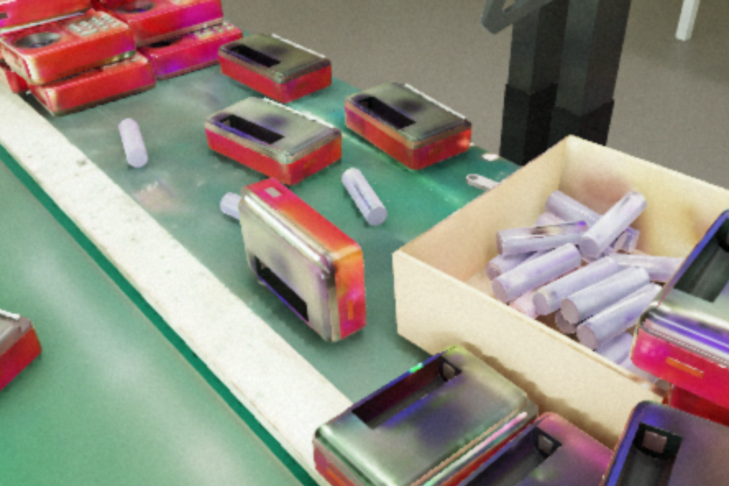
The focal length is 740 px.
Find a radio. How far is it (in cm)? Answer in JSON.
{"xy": [289, 229], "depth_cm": 47.7}
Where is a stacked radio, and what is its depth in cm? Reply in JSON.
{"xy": [86, 84], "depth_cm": 74.3}
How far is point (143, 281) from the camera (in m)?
0.545
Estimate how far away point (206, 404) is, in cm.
46.5
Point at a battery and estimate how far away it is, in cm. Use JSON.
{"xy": [365, 196], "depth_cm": 60.3}
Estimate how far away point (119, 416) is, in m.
0.458
